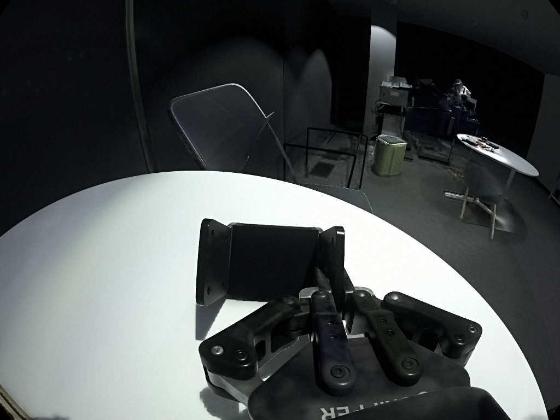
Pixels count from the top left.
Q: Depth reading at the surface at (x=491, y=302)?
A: It's about 46.1 in away.
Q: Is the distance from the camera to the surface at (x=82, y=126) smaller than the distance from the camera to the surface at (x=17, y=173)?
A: No.
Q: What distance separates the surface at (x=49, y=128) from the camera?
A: Its depth is about 18.7 in.
